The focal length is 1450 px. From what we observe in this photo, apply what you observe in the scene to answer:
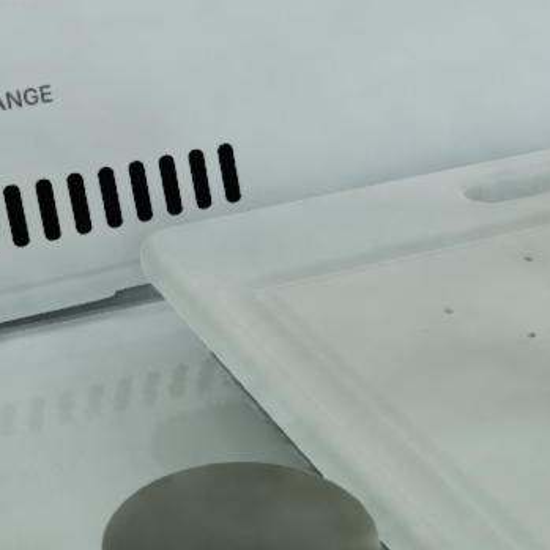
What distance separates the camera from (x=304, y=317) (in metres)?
0.40

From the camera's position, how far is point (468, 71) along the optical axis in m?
0.54

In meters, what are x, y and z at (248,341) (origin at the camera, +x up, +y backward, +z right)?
(-0.018, -0.390, -0.007)

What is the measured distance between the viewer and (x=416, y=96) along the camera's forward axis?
1.740 feet

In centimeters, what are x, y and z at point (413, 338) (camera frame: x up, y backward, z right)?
(-1.7, -39.0, 3.7)

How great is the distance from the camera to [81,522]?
0.38m

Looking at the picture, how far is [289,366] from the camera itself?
1.246 feet

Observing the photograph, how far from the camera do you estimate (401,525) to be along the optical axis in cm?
31.7

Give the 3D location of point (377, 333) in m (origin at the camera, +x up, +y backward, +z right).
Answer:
(-0.016, -0.393, 0.028)

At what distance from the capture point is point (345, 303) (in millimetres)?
409

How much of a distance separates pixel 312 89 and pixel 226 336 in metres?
0.15

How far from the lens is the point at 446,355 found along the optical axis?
15.03 inches

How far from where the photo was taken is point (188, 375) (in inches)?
17.89
